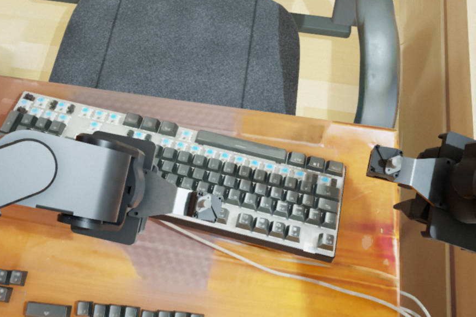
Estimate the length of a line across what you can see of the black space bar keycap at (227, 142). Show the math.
Actual size ≈ 11.8 cm
Opposite edges: (196, 135), (287, 157)
Apparent size = √((287 − 196)² + (157 − 135)²) = 94 px
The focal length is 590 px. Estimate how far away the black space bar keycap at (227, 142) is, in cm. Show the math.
Distance = focal length × actual size / apparent size = 590 × 11.8 / 94 = 74.1 cm
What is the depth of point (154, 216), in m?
0.711
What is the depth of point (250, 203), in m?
0.700
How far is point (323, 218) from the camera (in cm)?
69.8
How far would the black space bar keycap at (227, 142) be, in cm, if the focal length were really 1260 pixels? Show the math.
Distance = focal length × actual size / apparent size = 1260 × 11.8 / 94 = 158.2 cm
